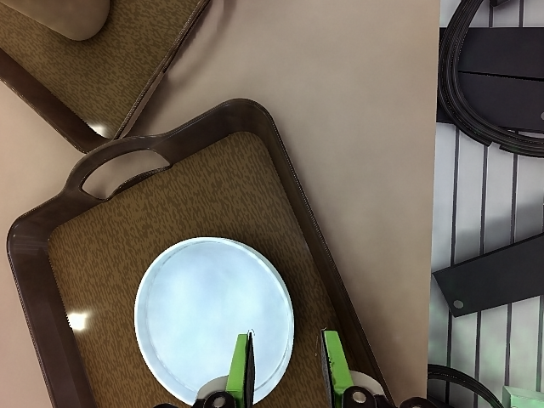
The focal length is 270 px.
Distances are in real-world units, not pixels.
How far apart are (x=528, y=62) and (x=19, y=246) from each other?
573 mm

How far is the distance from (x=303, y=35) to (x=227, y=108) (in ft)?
0.29

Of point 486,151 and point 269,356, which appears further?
point 486,151

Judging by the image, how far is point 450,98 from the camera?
31.3 cm

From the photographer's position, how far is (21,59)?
296 millimetres

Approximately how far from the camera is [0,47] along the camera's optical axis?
30.3 centimetres

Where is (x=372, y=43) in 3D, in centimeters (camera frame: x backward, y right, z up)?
(-21.1, 7.8, 12.4)

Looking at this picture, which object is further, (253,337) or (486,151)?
(486,151)

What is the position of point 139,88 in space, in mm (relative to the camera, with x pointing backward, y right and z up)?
(-259, -125, 109)

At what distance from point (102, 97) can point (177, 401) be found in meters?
0.30

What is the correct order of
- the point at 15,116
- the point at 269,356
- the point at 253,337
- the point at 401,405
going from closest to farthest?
1. the point at 401,405
2. the point at 269,356
3. the point at 253,337
4. the point at 15,116

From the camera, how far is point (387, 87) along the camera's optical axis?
20.9cm

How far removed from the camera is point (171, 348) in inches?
8.20

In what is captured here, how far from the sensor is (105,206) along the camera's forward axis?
26.7 cm

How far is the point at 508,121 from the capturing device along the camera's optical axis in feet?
1.02

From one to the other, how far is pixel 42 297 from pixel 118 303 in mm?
78

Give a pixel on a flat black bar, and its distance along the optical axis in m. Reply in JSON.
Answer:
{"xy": [509, 263], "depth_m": 0.310}

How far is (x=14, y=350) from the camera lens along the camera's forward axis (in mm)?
301
